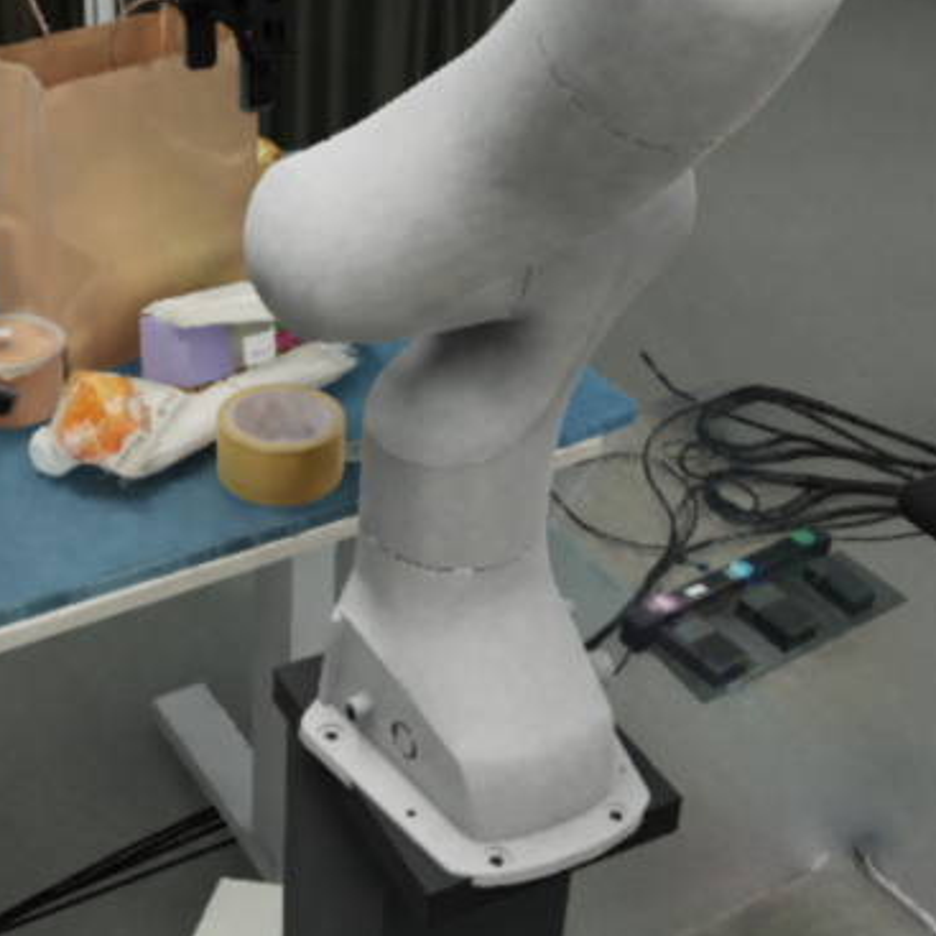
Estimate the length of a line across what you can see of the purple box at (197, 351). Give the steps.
Real size ≈ 7.3 cm
Edges: (140, 351), (232, 351)
Apparent size = 232 - 140 = 92 px
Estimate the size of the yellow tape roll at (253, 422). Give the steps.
Real size ≈ 9.5 cm
Edges: (217, 443), (344, 443)
Apparent size = 344 - 217 = 127 px
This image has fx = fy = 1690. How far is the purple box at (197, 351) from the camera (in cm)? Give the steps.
Distance = focal length · real size / apparent size = 1690 · 7.3 / 92 = 134.1 cm
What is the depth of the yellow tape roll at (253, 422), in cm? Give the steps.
Distance = focal length · real size / apparent size = 1690 · 9.5 / 127 = 126.4 cm
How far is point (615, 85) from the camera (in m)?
0.686
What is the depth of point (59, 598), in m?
1.169
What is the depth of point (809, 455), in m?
2.666
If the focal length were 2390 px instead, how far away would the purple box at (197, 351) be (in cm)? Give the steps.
Distance = focal length · real size / apparent size = 2390 · 7.3 / 92 = 189.6 cm
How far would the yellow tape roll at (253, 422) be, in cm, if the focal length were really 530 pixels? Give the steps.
Distance = focal length · real size / apparent size = 530 · 9.5 / 127 = 39.6 cm
